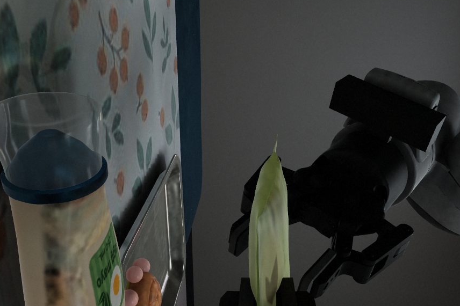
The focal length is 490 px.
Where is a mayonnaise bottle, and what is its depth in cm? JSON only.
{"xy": [65, 252], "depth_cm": 23.2}
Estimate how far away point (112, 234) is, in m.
0.28
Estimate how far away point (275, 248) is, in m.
0.17
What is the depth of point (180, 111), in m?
0.68
